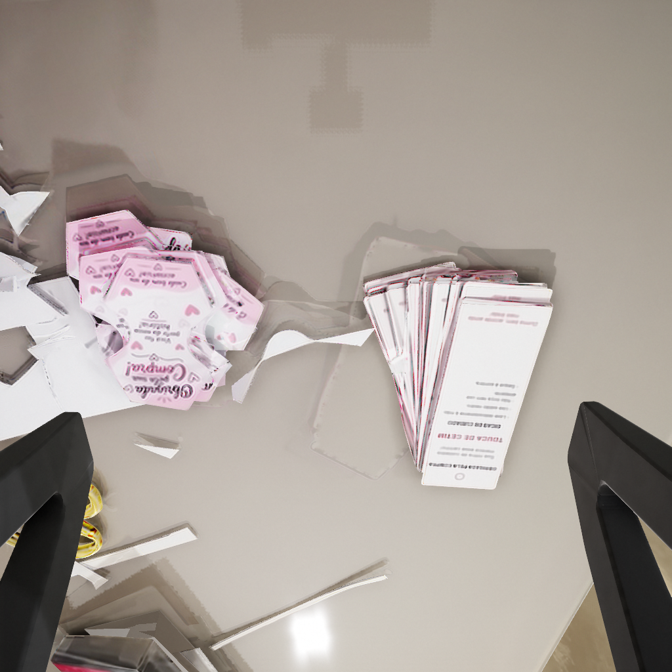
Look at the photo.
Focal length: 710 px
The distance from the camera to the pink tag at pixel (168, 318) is 12.7 in.
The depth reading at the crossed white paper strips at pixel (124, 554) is 17.3 in.
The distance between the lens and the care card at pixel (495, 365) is 13.6 in.
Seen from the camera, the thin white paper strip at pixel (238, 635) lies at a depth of 19.3 in.
